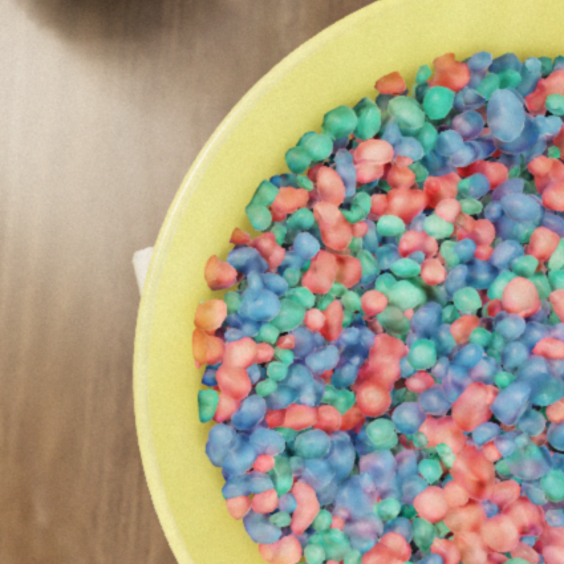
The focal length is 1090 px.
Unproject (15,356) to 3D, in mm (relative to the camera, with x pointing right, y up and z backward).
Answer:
(-74, -20, -295)

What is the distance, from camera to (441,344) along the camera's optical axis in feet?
0.86

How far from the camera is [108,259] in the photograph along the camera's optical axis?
29.8 centimetres

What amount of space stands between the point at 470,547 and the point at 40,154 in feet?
0.51

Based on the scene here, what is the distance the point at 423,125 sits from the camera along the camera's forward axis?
263 millimetres

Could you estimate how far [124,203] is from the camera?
0.980 feet

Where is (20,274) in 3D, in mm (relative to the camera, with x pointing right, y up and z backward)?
(-72, 2, -296)

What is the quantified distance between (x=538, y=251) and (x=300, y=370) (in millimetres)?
62

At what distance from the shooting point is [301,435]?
0.859 feet

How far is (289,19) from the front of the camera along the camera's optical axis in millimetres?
303

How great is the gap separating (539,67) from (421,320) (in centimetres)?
6.4

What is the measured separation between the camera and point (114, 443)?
29.6cm

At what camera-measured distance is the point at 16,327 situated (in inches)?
11.65

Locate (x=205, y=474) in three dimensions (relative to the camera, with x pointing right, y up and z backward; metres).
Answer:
(-0.018, -0.045, -0.250)

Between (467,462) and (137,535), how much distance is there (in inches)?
3.68

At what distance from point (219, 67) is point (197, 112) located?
0.01 meters

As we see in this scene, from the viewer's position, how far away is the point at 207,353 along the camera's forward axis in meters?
0.25
